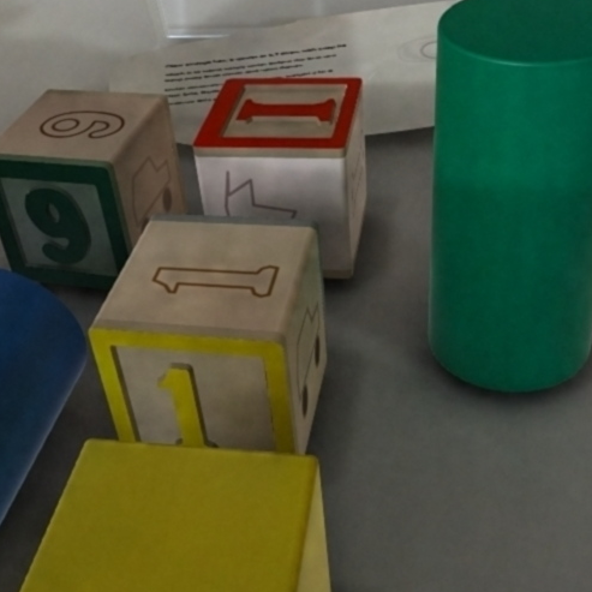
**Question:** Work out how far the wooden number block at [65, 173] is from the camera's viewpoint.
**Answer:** Somewhere near 16.7 centimeters.

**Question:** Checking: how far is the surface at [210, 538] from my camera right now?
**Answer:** 9.8 centimeters.

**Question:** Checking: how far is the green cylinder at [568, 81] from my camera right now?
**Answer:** Somewhere near 11.7 centimeters.

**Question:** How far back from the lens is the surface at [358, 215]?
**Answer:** About 18.7 centimeters.

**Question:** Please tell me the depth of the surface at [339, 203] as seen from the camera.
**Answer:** It's 16.9 centimeters away.

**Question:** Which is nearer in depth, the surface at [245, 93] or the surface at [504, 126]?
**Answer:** The surface at [504, 126], I think.

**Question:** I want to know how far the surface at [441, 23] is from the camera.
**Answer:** 12.8 centimeters, roughly.

